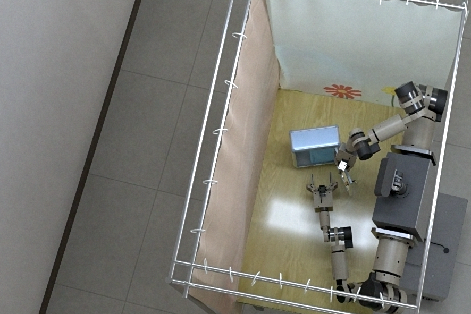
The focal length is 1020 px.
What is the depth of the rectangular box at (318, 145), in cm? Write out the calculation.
Actual size ≈ 21.3 cm
Endpoints: (290, 149), (340, 143)
Size in pixels = sqrt((340 - 290)^2 + (149 - 143)^2) = 50 px
Distance = focal length * actual size / size in pixels = 1020 * 21.3 / 50 = 434.5 cm
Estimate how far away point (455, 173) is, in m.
5.316
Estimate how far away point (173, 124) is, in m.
5.482
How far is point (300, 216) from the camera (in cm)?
454.6
